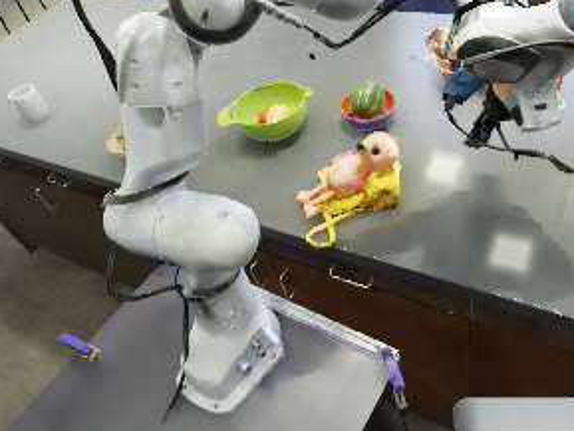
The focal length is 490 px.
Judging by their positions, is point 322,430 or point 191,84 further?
point 322,430

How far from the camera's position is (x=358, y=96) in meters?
1.174

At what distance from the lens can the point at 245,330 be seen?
87.3 centimetres

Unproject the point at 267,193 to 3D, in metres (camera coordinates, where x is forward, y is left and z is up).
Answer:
(1.141, 0.044, 0.052)

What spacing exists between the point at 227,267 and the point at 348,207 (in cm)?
40.7

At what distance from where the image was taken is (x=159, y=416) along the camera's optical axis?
915mm

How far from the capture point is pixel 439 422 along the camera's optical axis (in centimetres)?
147.4

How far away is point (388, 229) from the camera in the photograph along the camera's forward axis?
3.230 feet

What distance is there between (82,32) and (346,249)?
169.4cm

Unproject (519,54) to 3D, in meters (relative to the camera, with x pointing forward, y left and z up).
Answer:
(0.642, -0.315, 0.218)

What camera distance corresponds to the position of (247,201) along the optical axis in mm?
1139

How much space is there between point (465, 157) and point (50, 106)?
4.495ft

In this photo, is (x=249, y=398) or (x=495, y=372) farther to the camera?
(x=495, y=372)

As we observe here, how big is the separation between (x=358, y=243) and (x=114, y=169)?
73.8 centimetres

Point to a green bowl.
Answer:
(261, 96)

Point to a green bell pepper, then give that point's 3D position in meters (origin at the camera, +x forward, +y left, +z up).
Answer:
[366,94], at (1.162, -0.193, 0.292)

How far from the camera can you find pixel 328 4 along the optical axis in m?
0.611

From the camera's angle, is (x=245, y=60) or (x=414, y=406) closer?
(x=414, y=406)

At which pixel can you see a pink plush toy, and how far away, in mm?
[358, 169], 993 mm

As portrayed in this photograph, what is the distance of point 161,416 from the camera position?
0.914 meters
